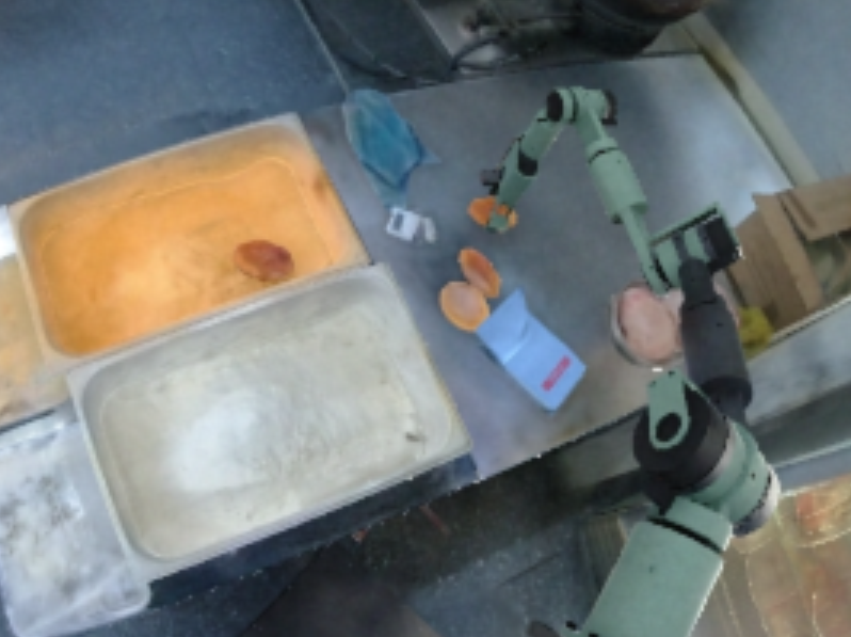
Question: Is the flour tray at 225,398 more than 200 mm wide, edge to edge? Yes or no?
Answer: Yes.

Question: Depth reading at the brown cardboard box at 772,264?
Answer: About 1195 mm.

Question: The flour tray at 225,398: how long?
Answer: About 530 mm.

